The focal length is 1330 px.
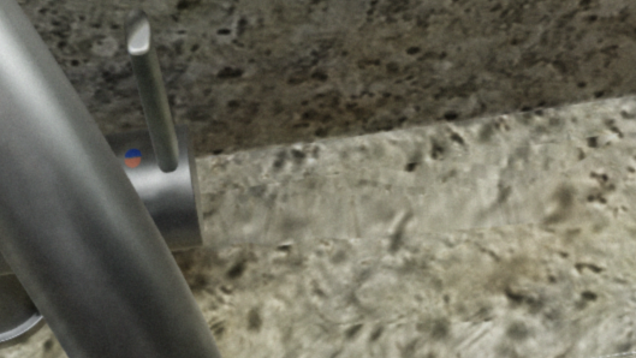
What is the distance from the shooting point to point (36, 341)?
0.541 meters

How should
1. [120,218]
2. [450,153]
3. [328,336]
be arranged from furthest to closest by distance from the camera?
[450,153], [328,336], [120,218]

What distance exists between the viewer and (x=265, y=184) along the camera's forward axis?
574 millimetres

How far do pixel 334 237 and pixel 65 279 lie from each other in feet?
1.171

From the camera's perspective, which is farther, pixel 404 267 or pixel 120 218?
pixel 404 267

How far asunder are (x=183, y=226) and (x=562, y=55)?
0.179m

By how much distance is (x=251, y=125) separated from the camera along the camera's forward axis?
0.564m

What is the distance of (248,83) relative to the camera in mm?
537

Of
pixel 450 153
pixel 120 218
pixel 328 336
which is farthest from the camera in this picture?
pixel 450 153

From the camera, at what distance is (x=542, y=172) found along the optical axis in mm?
572

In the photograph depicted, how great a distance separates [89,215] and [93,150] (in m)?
0.010

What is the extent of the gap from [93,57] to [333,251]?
0.427 ft

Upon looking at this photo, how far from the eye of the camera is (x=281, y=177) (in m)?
0.575

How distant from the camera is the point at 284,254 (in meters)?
0.557

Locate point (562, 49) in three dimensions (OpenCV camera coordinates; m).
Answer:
(0.101, -0.054, 0.550)

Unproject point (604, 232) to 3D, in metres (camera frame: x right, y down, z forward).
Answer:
(0.120, 0.022, 0.556)

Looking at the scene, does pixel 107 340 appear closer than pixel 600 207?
Yes

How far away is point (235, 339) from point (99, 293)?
1.094 feet

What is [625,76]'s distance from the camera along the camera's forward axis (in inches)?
22.61

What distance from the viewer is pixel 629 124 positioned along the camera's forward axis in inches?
22.92

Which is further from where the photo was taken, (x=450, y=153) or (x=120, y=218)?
(x=450, y=153)

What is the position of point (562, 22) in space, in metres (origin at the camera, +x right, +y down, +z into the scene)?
(0.098, -0.063, 0.533)

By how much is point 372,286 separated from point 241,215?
6.5cm
